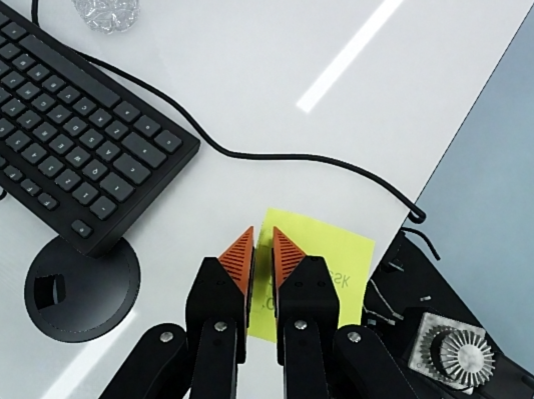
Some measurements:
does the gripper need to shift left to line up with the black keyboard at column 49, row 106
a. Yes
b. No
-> a
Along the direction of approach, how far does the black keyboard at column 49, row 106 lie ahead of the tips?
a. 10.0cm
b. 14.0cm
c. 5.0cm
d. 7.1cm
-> b
